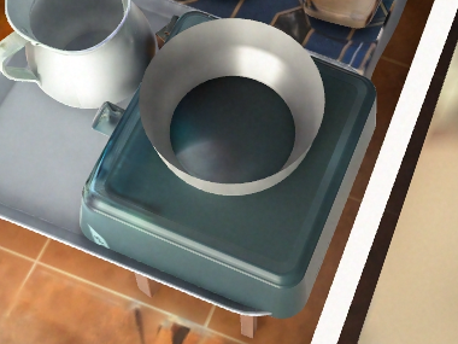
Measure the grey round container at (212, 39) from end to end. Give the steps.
Actual size ≈ 21.1 cm
Edges: (169, 41), (296, 167)
Apparent size = sqrt((296 - 169)^2 + (167 - 41)^2) = 179 px
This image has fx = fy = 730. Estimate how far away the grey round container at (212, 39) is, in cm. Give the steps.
Depth = focal length * actual size / apparent size = 730 * 21.1 / 179 = 86.1 cm
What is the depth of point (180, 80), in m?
0.90
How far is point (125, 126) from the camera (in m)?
0.89
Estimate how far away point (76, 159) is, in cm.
98.4
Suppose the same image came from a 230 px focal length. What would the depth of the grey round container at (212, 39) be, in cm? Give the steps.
Depth = focal length * actual size / apparent size = 230 * 21.1 / 179 = 27.1 cm
